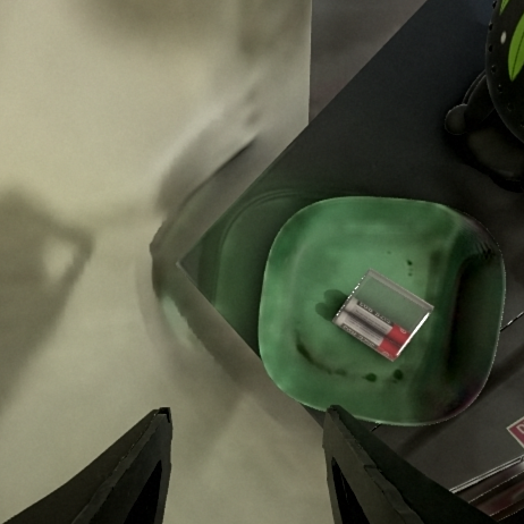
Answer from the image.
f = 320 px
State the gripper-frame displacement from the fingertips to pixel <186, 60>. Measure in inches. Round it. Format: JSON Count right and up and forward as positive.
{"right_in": -1, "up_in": 5, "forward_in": 5}
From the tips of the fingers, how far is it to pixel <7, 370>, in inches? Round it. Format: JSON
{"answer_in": 5}
